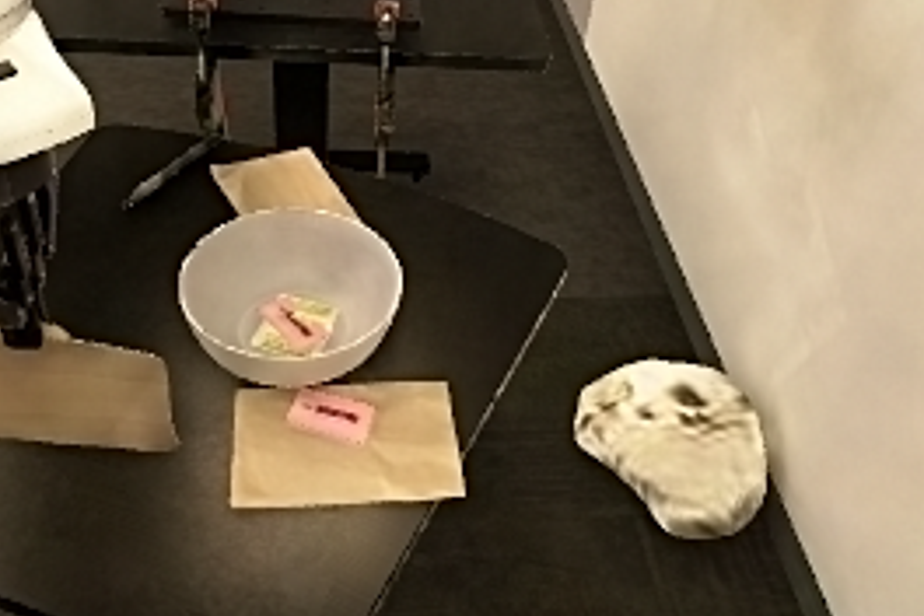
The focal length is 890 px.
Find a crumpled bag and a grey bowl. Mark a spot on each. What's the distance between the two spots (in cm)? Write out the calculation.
Crumpled bag: at (680, 470), depth ≈ 165.9 cm
Grey bowl: at (323, 267), depth ≈ 76.8 cm
Offset in the image plane ≈ 65.8 cm
Depth offset = 165.9 − 76.8 = 89.1 cm
Straight-line distance = √(offset in the image plane² + depth offset²) = √(65.8² + 89.1²) = 110.8 cm
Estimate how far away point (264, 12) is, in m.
1.042
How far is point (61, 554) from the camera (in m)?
0.568
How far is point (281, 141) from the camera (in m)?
1.256
